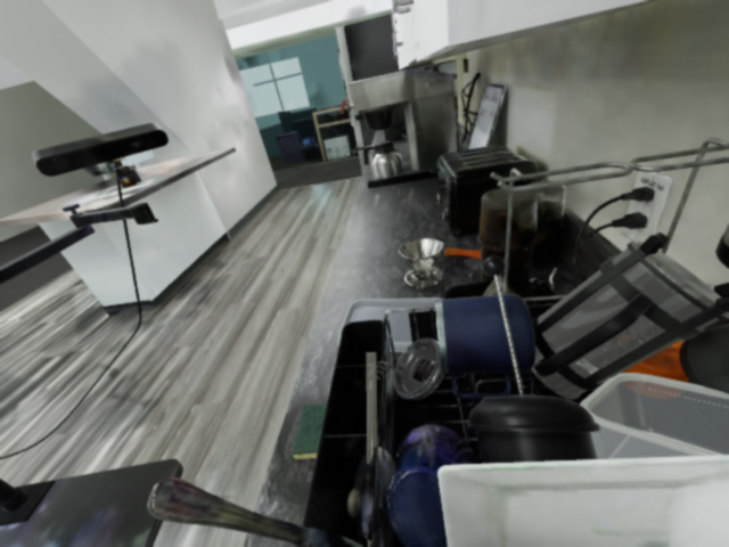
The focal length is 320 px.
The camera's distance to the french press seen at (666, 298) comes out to 285 mm.
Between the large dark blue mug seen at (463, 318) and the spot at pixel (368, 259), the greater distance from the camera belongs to the spot at pixel (368, 259).
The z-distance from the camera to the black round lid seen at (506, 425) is 245 mm.
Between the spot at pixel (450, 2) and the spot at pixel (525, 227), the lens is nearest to the spot at pixel (450, 2).
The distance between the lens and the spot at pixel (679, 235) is 442 mm.
